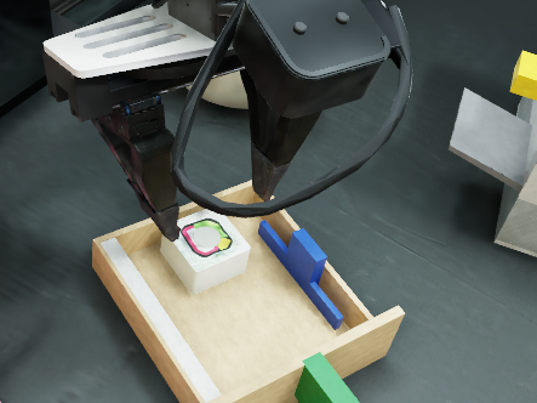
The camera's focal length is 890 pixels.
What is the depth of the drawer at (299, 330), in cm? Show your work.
True span: about 13.8 cm
Opposite edges: (139, 340), (399, 324)
Span in the image = sqrt((399 - 139)^2 + (340 - 324)^2) = 260 px
Distance from the camera = focal length * true span / span in the image = 890 * 13.8 / 260 = 47.2 cm
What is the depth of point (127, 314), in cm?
48.4
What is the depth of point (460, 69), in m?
0.700
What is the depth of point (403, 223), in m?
0.576
